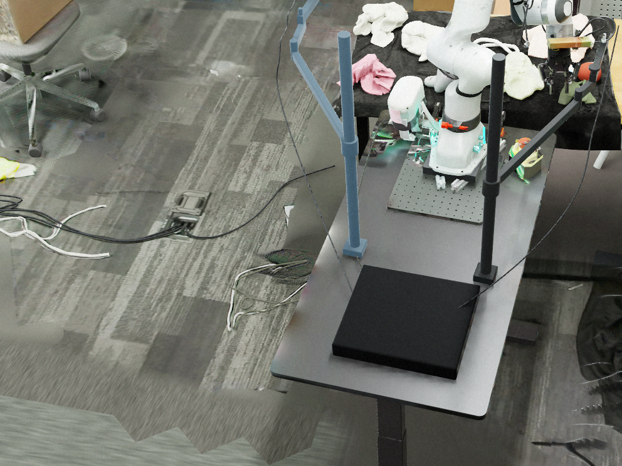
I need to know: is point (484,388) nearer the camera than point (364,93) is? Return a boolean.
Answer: true
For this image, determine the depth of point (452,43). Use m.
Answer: approximately 3.33 metres
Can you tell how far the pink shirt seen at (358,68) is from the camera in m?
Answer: approximately 3.89 metres
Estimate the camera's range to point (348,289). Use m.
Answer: approximately 3.26 metres
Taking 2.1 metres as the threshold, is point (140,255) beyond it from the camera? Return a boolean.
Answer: true
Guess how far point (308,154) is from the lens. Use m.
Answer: approximately 5.13 metres
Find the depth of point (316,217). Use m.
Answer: approximately 4.82 metres
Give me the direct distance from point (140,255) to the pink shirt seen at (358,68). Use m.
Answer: approximately 1.39 metres
